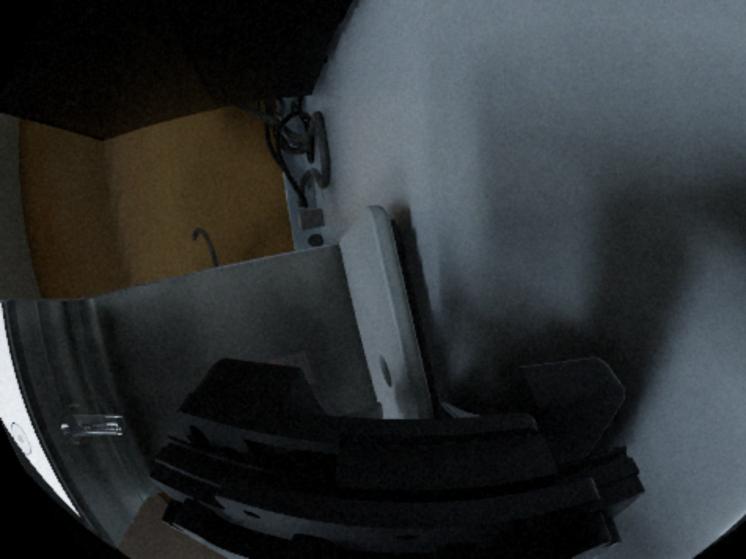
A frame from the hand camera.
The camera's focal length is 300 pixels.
Please report the distance between the fingertips and the flat rectangular tray located at [402, 295]. I need it in m. around 0.067 m
To aim at the spot at [226, 40], must I shift up or down in what my camera sees? up
how far to strafe and how far to raise or lower to aim at the spot at [200, 352]
I need it in m. left: 0.152 m; up: 0.001 m
How far ahead, along the approach direction, is the spot at [200, 352] from the gripper fingers, in m? around 0.027 m
Determine if the end effector, advanced 0.2 m along its pointing direction, would still be short of the spot at [226, 40]. no
